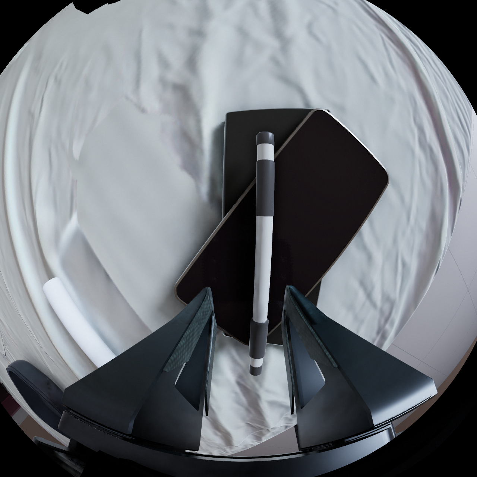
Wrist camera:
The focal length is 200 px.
The gripper must shift which way to line up with point (215, 308), left or right?
=> Left, judging by the image.
In which lateral direction, left or right, does the white paper roll @ (87, 332) sit relative to the gripper?
=> The white paper roll @ (87, 332)? left.
How far ahead of the fingertips is point (260, 267), measured along the gripper's pointing direction?
=> Roughly 1.6cm ahead of the tips.
How should I move — left/right, up/down — so the gripper aims at the white pen @ (265, 180)?
=> Approximately 0.9cm to the right and 5.2cm up.
Please check if the fingers are aligned to point (251, 146) within 4cm.
=> Nope
